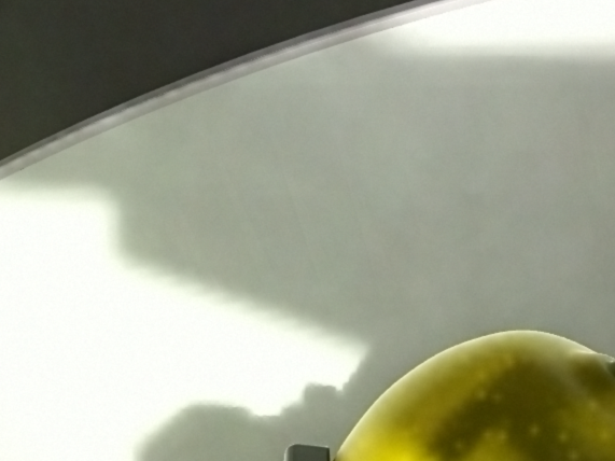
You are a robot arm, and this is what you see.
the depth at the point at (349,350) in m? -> Approximately 0.217m
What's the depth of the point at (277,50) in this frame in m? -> Approximately 0.207m
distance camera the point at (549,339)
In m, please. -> Approximately 0.152m
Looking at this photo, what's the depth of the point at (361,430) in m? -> Approximately 0.152m
